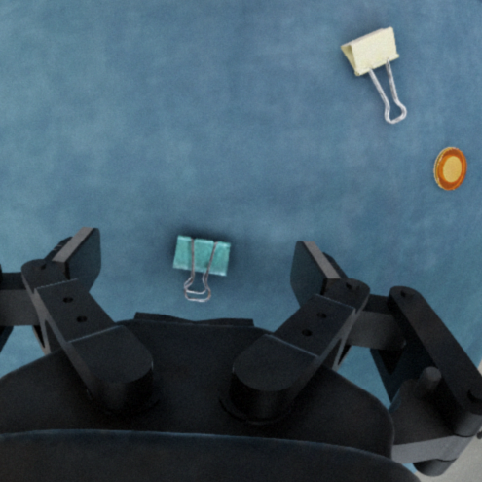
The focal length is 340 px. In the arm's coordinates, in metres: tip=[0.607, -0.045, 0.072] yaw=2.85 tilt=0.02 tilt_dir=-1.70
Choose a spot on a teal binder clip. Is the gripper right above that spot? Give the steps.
Teal binder clip: pixel (209, 257)
Spot straight below the gripper: (199, 214)
Error right in the picture ≈ 0.008 m
Error up in the picture ≈ -0.023 m
Picture right, in the arm's axes = (cos(yaw), sin(yaw)) = (cos(2.85), sin(2.85)) = (-0.958, 0.287)
Picture up, in the arm's axes = (-sin(yaw), cos(yaw)) = (-0.287, -0.958)
Move = error right · picture right + error up · picture up = 0.008 · (-0.958, 0.287) + (-0.023) · (-0.287, -0.958) = (-0.001, 0.024) m
Goal = tip + move = (0.607, -0.045) + (-0.001, 0.024) = (0.606, -0.021) m
Distance to move = √((-0.001)² + 0.024²) = 0.024 m
Lined up (within 0.02 m)? 0.024 ≥ 0.02, so no
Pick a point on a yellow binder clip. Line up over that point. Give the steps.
Yellow binder clip: pixel (379, 50)
Spot straight below the gripper: (199, 214)
Error right in the picture ≈ 0.098 m
Error up in the picture ≈ 0.108 m
Picture right, in the arm's axes = (cos(yaw), sin(yaw)) = (cos(2.85), sin(2.85)) = (-0.958, 0.287)
Picture up, in the arm's axes = (-sin(yaw), cos(yaw)) = (-0.287, -0.958)
Move = error right · picture right + error up · picture up = 0.098 · (-0.958, 0.287) + 0.108 · (-0.287, -0.958) = (-0.125, -0.075) m
Goal = tip + move = (0.607, -0.045) + (-0.125, -0.075) = (0.482, -0.120) m
Distance to move = √((-0.125)² + (-0.075)²) = 0.146 m
Lined up before the move (within 0.02 m)? 0.146 ≥ 0.02, so no
